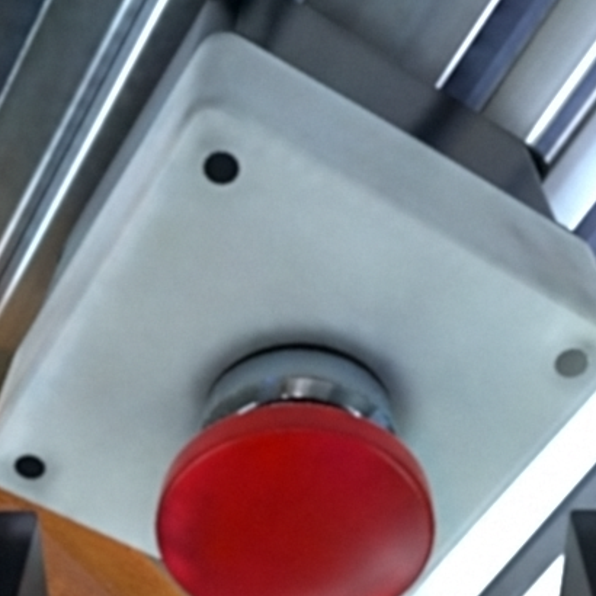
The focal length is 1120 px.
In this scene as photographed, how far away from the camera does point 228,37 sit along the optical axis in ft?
0.534

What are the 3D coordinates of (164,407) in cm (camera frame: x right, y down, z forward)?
(-1.9, 1.6, 16.4)

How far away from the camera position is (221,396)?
0.502 feet

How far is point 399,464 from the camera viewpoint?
0.136m

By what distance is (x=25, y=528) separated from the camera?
0.130m

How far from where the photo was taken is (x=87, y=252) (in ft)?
0.549

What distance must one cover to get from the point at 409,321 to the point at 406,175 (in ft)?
0.069

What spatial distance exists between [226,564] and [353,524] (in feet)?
0.058

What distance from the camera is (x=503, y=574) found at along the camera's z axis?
286mm

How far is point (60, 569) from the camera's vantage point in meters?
0.261

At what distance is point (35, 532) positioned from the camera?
13.2cm

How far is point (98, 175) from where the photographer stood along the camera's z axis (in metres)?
0.220

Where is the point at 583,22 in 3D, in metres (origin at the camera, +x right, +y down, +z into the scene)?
(0.052, -0.051, 0.204)

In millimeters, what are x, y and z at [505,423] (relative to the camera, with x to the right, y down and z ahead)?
(30, 18, 165)
